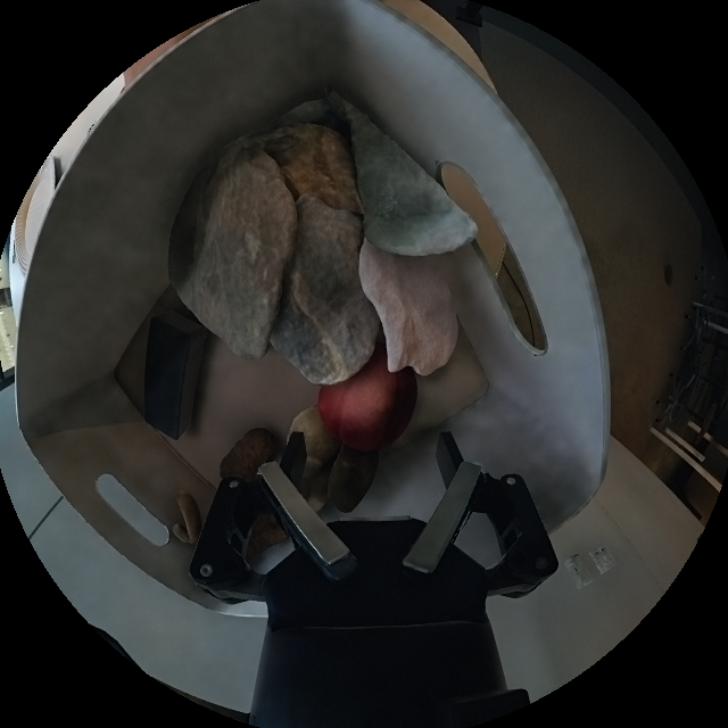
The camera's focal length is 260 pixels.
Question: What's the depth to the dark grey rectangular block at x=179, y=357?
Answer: 7.5 in

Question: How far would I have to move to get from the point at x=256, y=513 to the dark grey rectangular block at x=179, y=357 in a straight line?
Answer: 6.2 in

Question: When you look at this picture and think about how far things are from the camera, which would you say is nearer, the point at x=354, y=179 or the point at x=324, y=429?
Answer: The point at x=354, y=179

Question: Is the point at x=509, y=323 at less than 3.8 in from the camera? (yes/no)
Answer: No

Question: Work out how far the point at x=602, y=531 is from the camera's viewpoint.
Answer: 22.4 in

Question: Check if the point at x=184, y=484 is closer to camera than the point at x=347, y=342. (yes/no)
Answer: No

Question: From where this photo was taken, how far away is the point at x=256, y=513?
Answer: 4.3 in

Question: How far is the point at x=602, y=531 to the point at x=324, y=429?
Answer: 48.1 in

